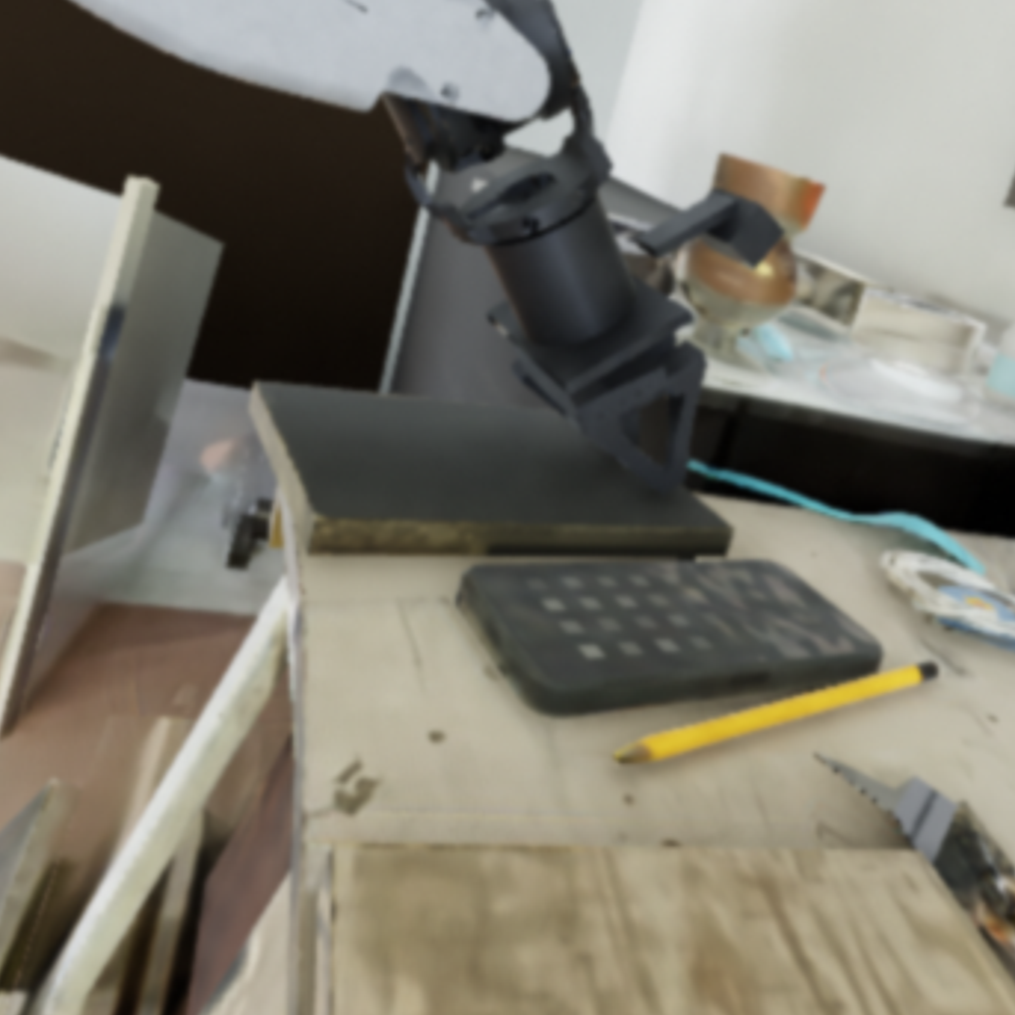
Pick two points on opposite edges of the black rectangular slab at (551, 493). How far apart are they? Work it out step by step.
Actual span ≈ 20.8 cm
Opposite edges: (272, 466), (712, 510)
Apparent span = sqrt((712 - 272)^2 + (510 - 466)^2) = 442 px
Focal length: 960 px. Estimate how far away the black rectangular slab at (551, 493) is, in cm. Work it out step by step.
Depth = focal length * actual span / apparent span = 960 * 20.8 / 442 = 45.2 cm
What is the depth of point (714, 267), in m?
0.569
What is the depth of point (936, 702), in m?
0.391
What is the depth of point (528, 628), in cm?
33.3
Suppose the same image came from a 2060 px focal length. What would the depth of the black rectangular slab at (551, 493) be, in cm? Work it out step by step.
Depth = focal length * actual span / apparent span = 2060 * 20.8 / 442 = 96.9 cm
